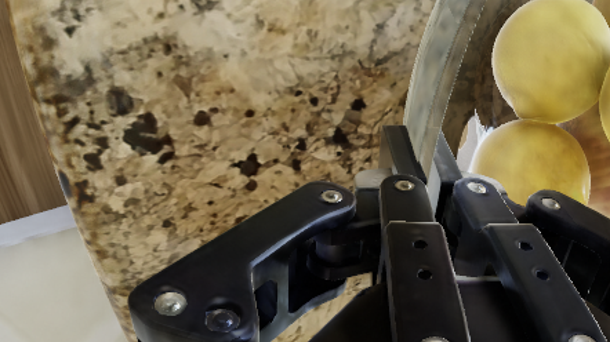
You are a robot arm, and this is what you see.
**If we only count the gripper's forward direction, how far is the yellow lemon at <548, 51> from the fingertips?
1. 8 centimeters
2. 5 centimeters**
2

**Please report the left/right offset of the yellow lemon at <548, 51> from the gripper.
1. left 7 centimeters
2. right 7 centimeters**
2

